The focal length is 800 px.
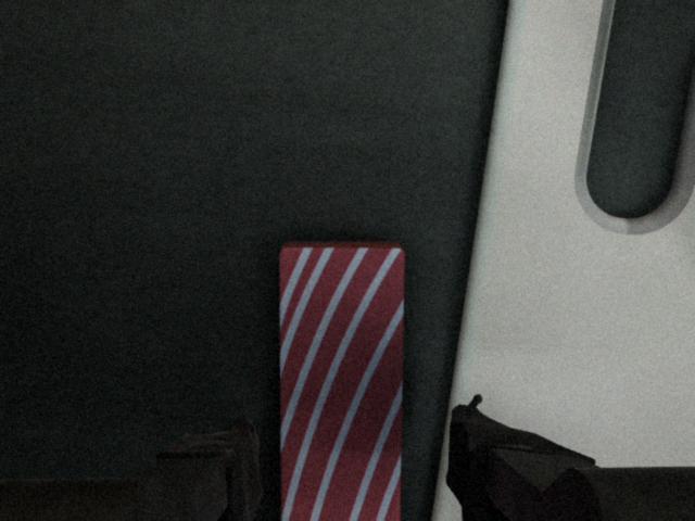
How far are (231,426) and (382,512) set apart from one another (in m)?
0.041

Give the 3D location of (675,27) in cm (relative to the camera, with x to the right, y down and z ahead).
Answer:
(7.1, -5.0, 17.2)

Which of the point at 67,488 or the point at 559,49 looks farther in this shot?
the point at 559,49

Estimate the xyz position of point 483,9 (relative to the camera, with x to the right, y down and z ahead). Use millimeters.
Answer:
(29, -54, 171)

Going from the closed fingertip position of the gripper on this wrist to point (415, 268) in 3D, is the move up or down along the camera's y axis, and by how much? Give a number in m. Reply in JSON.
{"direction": "up", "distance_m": 0.038}

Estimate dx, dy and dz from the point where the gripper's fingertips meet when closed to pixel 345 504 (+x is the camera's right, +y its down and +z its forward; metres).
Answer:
(-0.002, 0.014, 0.007)

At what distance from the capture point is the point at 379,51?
0.565ft

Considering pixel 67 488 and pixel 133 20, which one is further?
pixel 133 20

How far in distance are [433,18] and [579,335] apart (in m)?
0.076

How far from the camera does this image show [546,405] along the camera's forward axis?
0.178 metres

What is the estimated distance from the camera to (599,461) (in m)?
0.181

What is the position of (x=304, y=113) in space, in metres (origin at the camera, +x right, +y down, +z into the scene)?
(-0.009, -0.032, 0.174)

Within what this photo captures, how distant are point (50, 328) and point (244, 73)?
7.2cm

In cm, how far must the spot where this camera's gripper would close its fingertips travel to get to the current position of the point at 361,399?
1.0

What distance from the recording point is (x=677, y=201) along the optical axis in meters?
0.172

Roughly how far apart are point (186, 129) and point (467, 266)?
6.9cm

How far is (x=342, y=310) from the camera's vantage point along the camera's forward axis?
0.169 m

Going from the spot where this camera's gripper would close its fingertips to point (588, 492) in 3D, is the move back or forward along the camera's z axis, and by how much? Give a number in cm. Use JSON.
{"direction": "back", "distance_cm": 7.4}

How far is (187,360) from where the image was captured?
18.2 centimetres

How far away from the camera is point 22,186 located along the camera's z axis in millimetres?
175

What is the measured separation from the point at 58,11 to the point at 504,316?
116 millimetres

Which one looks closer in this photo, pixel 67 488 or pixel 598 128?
pixel 67 488

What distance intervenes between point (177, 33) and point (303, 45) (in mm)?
27

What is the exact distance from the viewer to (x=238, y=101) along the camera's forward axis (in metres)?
0.173

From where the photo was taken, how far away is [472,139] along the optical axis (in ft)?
0.575
